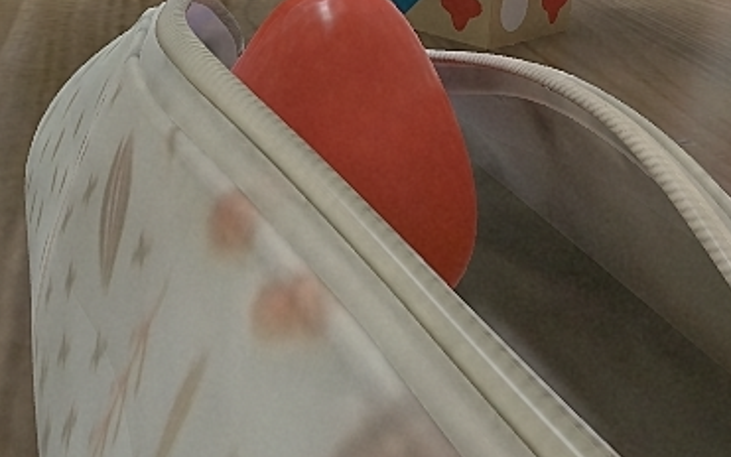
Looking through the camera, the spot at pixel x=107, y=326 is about 9cm away.
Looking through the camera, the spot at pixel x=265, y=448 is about 6cm away.
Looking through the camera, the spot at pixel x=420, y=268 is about 6cm away.
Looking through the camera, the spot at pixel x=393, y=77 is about 11cm away.
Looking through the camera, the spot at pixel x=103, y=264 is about 9cm away.
